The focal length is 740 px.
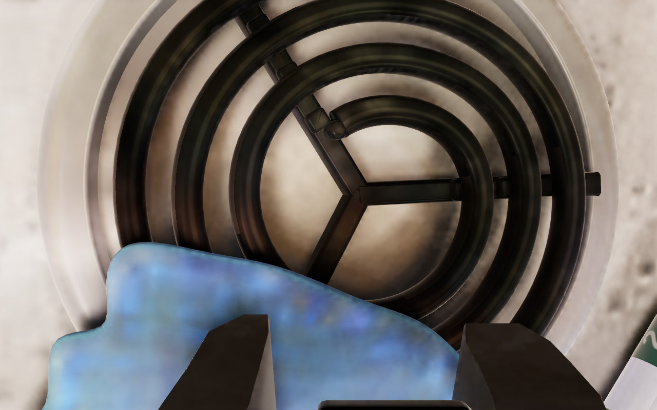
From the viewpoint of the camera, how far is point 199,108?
0.475ft

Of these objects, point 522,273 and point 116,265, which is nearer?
point 116,265

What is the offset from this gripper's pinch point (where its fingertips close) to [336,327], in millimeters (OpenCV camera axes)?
(-5, -6, 7)

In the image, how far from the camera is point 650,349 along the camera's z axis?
0.591ft

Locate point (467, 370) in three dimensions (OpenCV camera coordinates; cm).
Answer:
(2.4, 2.9, 12.9)

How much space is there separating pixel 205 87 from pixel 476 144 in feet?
0.190

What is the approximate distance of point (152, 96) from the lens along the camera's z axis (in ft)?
0.468

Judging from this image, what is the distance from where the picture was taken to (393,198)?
16.2 centimetres

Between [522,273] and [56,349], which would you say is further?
[522,273]

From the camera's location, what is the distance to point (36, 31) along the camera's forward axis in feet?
0.507

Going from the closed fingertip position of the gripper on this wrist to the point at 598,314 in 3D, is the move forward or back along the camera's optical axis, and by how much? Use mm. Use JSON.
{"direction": "forward", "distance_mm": 48}

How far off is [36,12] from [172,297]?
67 millimetres

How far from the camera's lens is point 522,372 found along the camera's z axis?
0.119 metres

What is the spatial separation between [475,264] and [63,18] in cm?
10.2

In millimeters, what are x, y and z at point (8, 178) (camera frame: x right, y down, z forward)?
(-67, -6, 155)

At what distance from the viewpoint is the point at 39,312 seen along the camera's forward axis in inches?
6.19

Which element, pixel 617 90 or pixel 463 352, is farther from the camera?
pixel 617 90

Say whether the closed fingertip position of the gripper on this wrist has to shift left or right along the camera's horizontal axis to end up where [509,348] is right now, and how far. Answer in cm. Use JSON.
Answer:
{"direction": "right", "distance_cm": 2.4}

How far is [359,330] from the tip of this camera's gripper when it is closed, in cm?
0.9

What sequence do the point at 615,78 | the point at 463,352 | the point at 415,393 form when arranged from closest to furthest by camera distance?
1. the point at 463,352
2. the point at 415,393
3. the point at 615,78

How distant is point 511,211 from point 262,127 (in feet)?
0.193

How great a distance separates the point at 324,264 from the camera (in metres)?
0.159

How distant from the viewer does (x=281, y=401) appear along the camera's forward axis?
0.148 metres

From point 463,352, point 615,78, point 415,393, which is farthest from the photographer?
point 615,78

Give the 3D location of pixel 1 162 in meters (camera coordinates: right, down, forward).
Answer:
(-0.068, -0.009, 0.154)

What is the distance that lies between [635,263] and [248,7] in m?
0.117

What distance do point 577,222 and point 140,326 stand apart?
3.79 inches
